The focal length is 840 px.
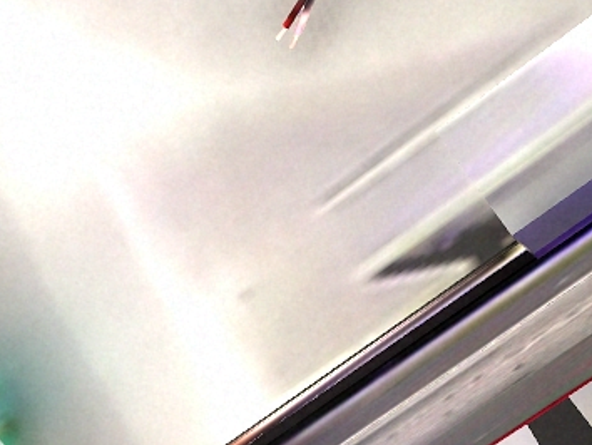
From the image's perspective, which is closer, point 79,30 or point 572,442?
point 79,30

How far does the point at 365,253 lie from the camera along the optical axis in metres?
0.219

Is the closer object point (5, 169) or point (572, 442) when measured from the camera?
point (5, 169)

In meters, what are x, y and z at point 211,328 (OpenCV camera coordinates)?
(-0.023, 0.028, 0.224)

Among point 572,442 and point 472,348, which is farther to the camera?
point 572,442

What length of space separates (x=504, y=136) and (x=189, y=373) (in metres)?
0.103

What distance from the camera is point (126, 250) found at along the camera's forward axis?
22.1 centimetres

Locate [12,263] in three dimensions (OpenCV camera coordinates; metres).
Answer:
(-0.076, 0.011, 0.223)

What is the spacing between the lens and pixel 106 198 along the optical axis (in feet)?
0.718

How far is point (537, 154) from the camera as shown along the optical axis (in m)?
0.213

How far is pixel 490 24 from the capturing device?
0.208 m

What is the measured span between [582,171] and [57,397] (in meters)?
0.151

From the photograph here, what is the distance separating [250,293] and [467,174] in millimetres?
64

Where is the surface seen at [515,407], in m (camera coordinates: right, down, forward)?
(0.069, 0.058, 0.262)

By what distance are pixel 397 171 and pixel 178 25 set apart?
0.066 m

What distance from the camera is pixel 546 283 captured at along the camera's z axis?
0.217 meters

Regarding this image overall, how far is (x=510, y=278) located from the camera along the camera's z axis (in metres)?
0.215

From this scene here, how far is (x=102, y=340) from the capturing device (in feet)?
0.739

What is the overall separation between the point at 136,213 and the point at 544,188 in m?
0.105

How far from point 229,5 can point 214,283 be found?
0.071 meters

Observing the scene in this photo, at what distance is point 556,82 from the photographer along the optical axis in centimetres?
21.0
